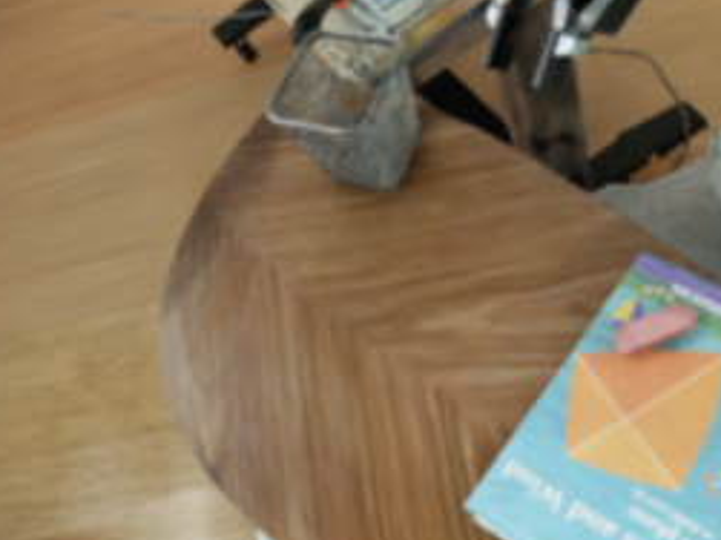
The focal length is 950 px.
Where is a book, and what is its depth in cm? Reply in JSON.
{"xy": [636, 461], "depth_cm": 63.8}
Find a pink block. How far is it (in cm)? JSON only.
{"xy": [685, 323], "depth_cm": 65.7}
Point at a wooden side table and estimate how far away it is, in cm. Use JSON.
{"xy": [397, 326], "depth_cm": 78.6}
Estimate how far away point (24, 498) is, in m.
2.062
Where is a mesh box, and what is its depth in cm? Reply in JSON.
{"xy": [389, 159], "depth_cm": 81.3}
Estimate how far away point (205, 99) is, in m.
2.515
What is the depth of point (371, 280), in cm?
81.5
